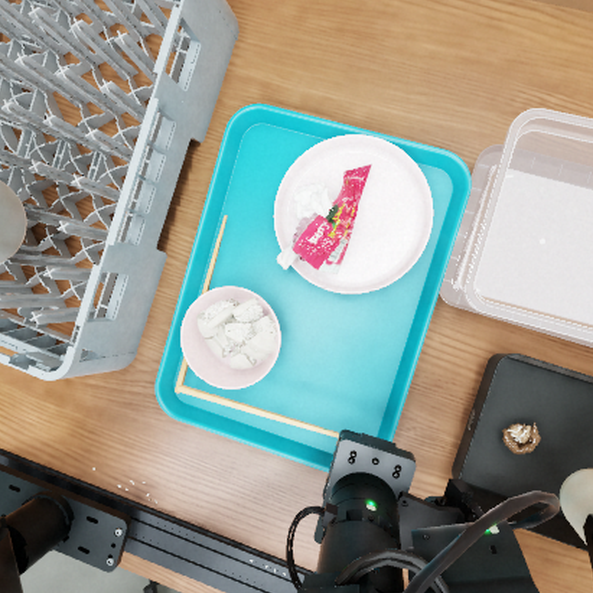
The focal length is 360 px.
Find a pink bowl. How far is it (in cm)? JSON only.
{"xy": [227, 378], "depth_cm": 43.2}
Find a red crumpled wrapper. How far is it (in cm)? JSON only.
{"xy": [331, 230], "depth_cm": 40.6}
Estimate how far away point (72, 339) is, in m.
0.473
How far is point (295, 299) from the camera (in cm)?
45.5
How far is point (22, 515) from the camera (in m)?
0.406
